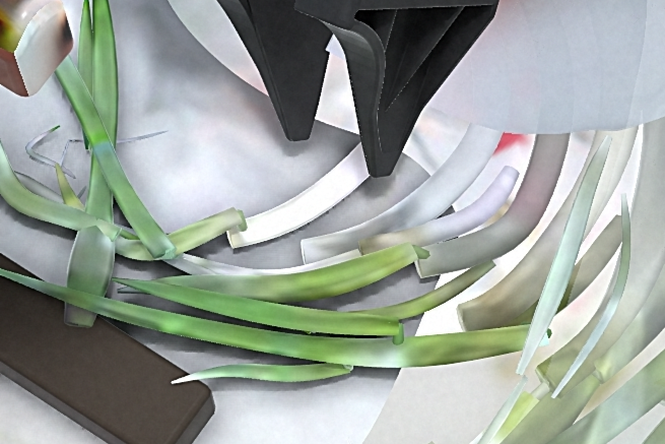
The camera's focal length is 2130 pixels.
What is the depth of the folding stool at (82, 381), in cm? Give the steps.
Actual size ≈ 3.7 cm
Opposite edges: (62, 413), (117, 328)
Size in pixels = √((117 − 62)² + (413 − 328)²) = 101 px
Distance = focal length × actual size / size in pixels = 2130 × 3.7 / 101 = 78.0 cm
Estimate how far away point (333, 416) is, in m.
0.778
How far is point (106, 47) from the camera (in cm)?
83.1
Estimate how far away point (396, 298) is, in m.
0.796
